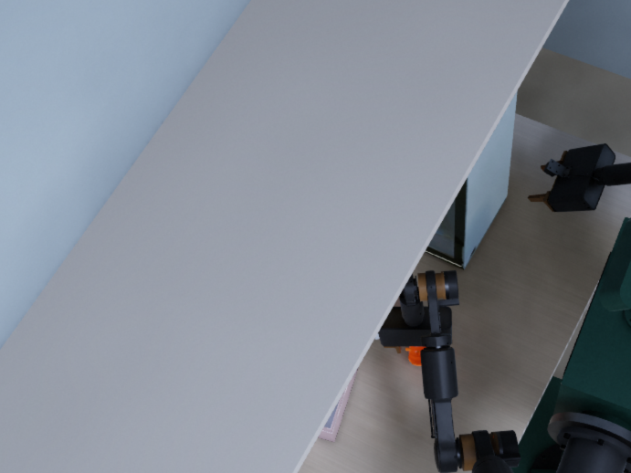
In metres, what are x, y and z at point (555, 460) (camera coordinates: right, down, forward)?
(0.567, 0.529, 2.670)

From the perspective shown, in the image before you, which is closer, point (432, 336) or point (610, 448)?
point (610, 448)

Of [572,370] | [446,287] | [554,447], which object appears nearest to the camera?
[572,370]

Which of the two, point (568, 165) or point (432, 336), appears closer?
point (432, 336)

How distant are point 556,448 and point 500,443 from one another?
72.7 cm

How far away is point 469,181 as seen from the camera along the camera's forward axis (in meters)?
2.087

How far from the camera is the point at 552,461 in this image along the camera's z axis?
2670mm

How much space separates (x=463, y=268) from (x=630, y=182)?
388 millimetres

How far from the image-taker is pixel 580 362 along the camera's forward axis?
1.753 meters

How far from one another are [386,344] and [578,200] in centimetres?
47.8

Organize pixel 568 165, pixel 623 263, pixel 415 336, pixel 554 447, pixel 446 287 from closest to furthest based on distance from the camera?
pixel 623 263 < pixel 446 287 < pixel 415 336 < pixel 568 165 < pixel 554 447

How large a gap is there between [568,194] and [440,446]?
23.65 inches

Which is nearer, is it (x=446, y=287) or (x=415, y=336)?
(x=446, y=287)

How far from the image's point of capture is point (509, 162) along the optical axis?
2320 millimetres

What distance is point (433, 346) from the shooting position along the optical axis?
2.015 metres

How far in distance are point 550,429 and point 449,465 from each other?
26.3 centimetres

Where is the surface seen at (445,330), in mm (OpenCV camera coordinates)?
(246, 177, 2140)

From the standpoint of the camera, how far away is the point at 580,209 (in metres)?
2.281

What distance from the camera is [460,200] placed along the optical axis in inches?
84.34

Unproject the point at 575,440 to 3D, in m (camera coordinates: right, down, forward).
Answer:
(0.404, 0.317, 1.759)

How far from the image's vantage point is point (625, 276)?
162.1cm

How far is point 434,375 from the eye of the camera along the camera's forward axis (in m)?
2.012

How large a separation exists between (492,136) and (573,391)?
1.826 feet
